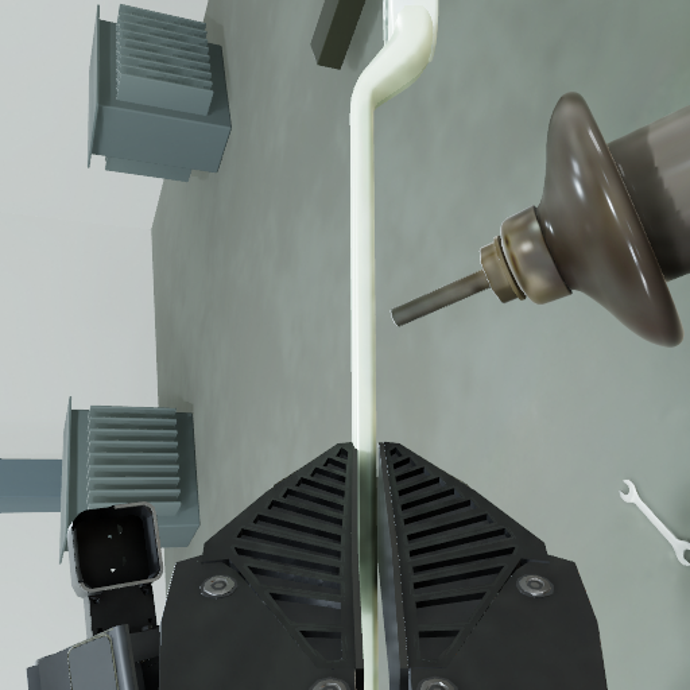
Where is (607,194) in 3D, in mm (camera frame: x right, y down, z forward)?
(108, -62, 318)

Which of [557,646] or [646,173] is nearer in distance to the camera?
[557,646]

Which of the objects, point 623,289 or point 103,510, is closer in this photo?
point 623,289

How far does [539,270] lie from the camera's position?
372 millimetres

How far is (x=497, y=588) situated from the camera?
0.118m

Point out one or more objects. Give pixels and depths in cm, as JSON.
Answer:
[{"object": "silver open-end wrench", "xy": [647, 511], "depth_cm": 124.9}, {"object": "dark brown insulator", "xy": [630, 213], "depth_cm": 31.6}]

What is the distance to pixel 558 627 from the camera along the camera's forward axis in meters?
0.110

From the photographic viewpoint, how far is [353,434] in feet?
0.529

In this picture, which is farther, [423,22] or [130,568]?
[130,568]

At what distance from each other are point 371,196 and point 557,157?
0.208m

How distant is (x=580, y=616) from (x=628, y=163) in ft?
0.918

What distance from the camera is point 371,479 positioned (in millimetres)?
159

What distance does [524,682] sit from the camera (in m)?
0.100

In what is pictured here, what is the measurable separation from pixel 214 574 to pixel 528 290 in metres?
0.287

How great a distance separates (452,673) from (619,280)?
0.860ft

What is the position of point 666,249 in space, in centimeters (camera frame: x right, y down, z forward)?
(14.4, -4.2, 34.6)

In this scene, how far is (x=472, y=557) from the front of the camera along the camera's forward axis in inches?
4.94

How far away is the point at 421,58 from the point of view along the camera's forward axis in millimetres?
170
